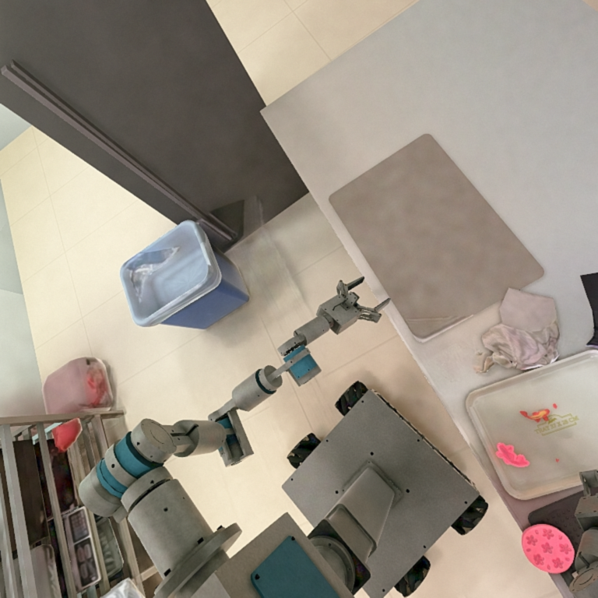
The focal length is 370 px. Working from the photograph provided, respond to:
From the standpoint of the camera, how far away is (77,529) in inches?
69.59

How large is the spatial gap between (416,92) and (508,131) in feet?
1.14

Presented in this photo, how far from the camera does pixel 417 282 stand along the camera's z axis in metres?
1.15

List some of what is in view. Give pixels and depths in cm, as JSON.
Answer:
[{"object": "blue bin", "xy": [198, 287], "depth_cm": 174.6}, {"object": "grey-brown mat", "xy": [420, 195], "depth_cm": 121.1}, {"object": "crumpled cloth", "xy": [528, 314], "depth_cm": 102.0}, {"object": "pink flower mould", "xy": [557, 548], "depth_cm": 88.2}]

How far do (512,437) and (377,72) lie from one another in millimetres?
1299

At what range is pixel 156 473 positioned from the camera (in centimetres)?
64.0

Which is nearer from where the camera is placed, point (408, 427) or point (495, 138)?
point (495, 138)

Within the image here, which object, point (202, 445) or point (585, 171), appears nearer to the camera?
point (202, 445)

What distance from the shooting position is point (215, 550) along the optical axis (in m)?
0.55

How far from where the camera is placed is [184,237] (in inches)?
76.31

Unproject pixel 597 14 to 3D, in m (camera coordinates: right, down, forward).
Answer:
(0.936, -0.892, 1.168)

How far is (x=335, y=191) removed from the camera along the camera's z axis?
1315 millimetres

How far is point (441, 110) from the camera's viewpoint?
1.26 m

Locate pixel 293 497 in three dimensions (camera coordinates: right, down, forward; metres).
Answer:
(-0.025, 0.858, 1.606)

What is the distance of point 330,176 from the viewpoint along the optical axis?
1.34 metres

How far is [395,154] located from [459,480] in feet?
4.03

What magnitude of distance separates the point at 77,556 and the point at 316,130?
2.14 metres

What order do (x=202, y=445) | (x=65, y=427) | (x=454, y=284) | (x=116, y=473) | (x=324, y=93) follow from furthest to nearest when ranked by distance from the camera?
(x=65, y=427)
(x=324, y=93)
(x=454, y=284)
(x=202, y=445)
(x=116, y=473)
